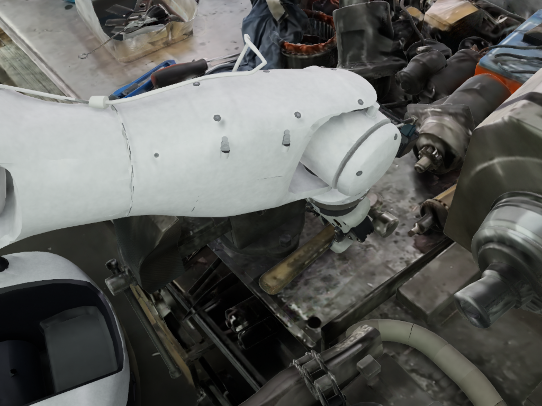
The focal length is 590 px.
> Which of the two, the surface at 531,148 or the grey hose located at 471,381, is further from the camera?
the grey hose located at 471,381
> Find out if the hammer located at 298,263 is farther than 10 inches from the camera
yes
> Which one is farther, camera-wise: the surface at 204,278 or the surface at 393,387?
the surface at 204,278
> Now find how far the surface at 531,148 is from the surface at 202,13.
33 inches
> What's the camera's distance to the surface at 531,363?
25 inches
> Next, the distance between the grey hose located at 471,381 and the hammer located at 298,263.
9 inches
